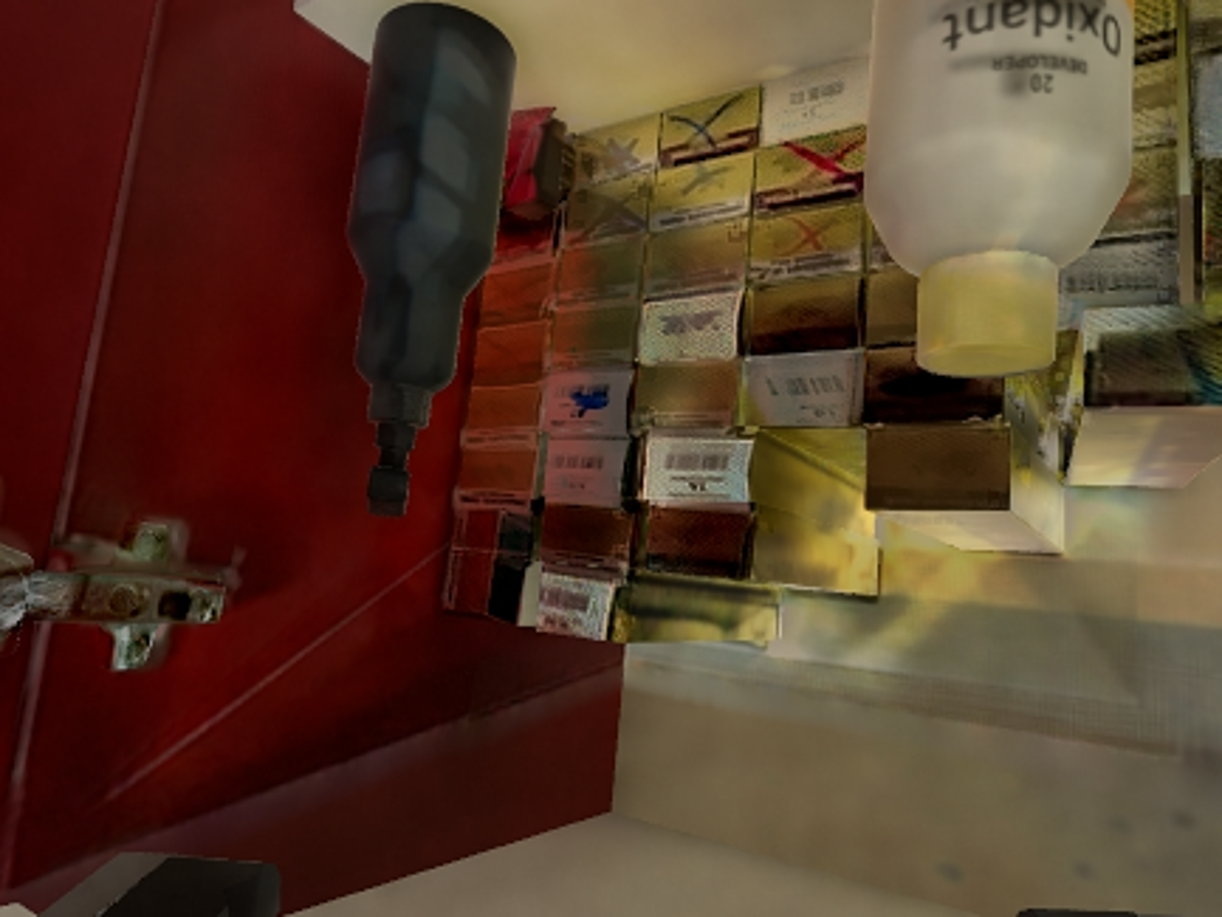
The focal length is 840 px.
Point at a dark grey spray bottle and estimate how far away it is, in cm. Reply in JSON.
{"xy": [407, 213], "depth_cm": 30.3}
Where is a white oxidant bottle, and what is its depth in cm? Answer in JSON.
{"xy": [1000, 26], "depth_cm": 20.1}
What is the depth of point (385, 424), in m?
0.313
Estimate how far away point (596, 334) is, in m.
0.373
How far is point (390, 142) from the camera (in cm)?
30.8
